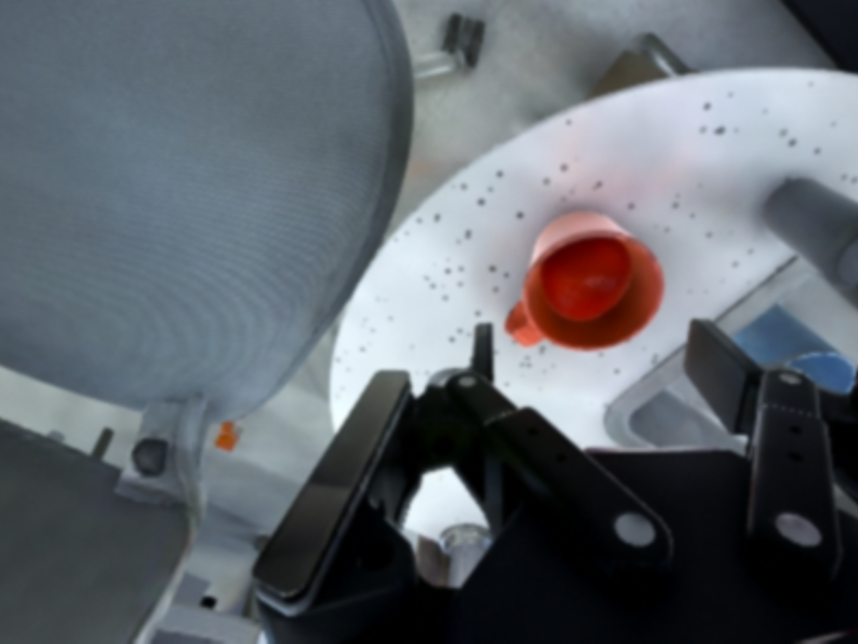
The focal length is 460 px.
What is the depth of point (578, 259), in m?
0.185
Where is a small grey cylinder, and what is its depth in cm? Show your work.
Location: (841, 238)
Endpoints: (814, 268), (852, 198)
Apparent size = sqrt((852 - 814)^2 + (268 - 198)^2) = 80 px
Real size ≈ 3.0 cm
Depth = focal length * real size / apparent size = 460 * 3.0 / 80 = 17.2 cm
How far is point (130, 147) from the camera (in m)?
0.298
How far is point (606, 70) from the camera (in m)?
0.681
